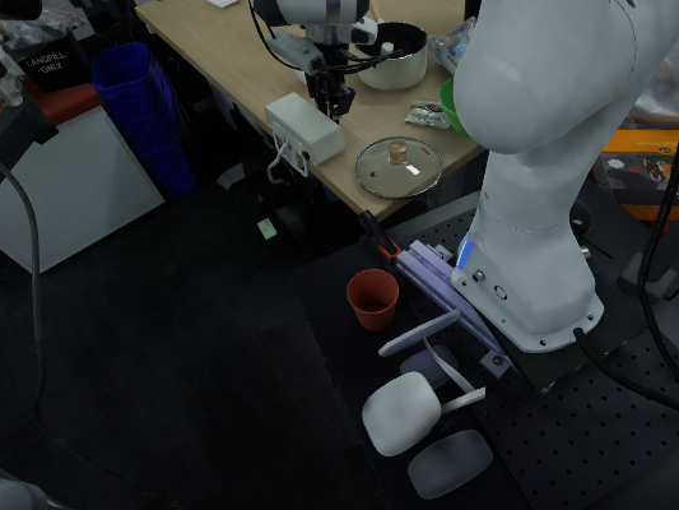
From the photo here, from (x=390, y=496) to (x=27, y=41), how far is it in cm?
160.3

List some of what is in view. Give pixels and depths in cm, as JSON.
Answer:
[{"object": "red cup", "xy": [378, 300], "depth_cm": 70.3}, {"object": "white power strip box", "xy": [291, 128], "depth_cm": 86.3}, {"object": "glass pot lid", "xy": [418, 170], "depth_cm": 80.2}]

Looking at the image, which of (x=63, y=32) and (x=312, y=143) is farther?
(x=63, y=32)

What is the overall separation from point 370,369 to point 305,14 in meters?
0.54

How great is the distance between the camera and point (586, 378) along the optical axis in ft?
1.91

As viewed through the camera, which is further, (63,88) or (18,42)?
(63,88)

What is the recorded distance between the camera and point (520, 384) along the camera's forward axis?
23.20 inches

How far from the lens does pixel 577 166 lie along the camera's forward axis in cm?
43.8

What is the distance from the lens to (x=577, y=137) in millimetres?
433

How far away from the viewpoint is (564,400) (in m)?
0.57

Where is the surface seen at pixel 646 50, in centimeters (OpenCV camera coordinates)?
(25.7, -17.1, 34.7)

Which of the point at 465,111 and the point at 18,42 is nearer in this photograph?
the point at 465,111

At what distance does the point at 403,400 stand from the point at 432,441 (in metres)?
0.12

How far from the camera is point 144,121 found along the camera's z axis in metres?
1.63

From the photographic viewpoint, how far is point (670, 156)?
97.1 cm

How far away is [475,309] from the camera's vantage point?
0.62m

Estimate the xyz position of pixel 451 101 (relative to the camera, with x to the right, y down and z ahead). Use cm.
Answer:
(23.8, -32.5, 90.3)

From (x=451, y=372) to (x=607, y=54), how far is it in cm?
37.9
